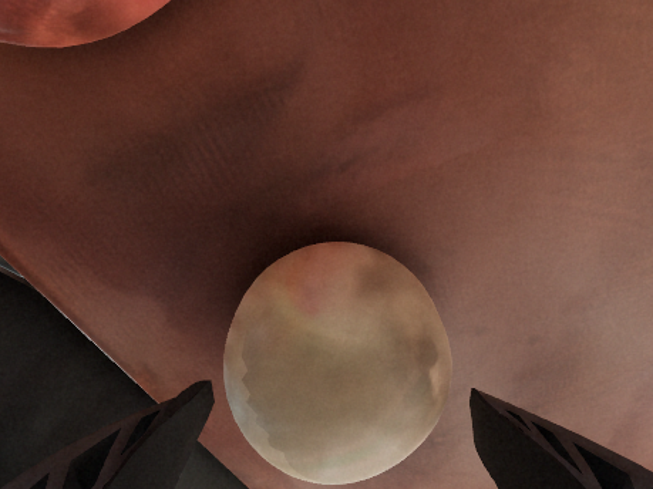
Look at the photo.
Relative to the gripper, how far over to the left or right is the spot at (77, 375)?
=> 12.3cm left.
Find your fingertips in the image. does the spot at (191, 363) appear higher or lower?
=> Higher.
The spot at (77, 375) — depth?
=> 15.6cm.
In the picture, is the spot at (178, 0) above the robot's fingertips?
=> Yes.
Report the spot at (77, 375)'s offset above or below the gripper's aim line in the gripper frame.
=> 2.2cm down.
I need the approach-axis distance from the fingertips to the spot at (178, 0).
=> 2.2cm.
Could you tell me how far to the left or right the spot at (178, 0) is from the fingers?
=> 4.0cm left.
